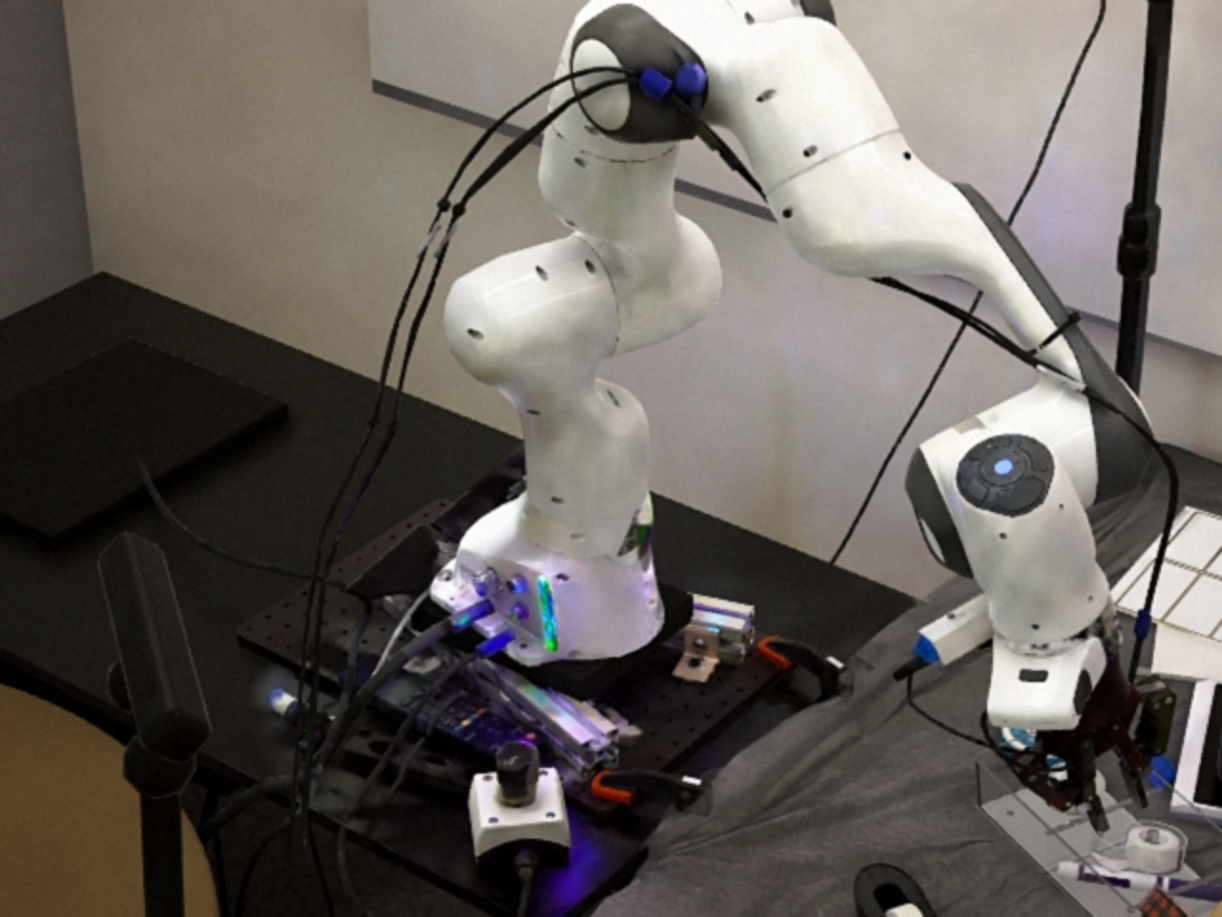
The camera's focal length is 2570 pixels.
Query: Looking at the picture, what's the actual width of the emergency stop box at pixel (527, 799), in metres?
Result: 0.08 m wide.
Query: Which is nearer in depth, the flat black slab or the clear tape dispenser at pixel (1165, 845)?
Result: Closer: the clear tape dispenser
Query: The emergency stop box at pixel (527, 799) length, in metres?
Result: Best guess, 0.12 m.
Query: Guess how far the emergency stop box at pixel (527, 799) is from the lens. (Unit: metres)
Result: 2.17 m or so.
